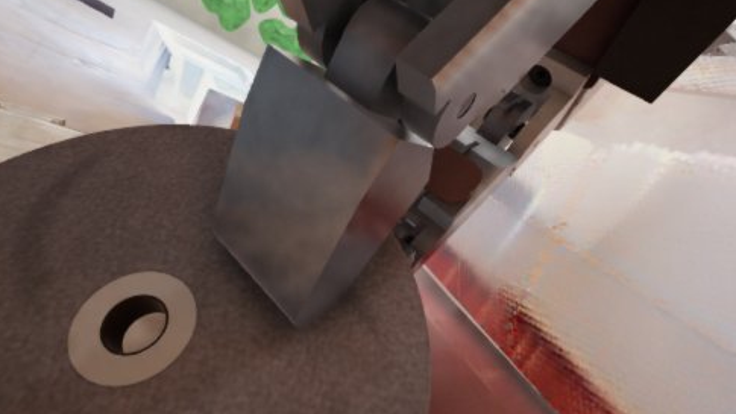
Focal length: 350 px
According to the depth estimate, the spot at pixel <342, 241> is 65 mm from the camera.
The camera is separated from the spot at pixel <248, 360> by 79 mm.
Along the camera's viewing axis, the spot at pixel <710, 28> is 114 mm out.
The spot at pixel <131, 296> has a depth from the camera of 84 mm.
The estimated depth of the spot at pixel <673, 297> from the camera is 250 mm.
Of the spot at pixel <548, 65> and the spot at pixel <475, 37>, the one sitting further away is the spot at pixel <548, 65>.
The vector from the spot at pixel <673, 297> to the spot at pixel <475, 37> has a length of 293 mm.
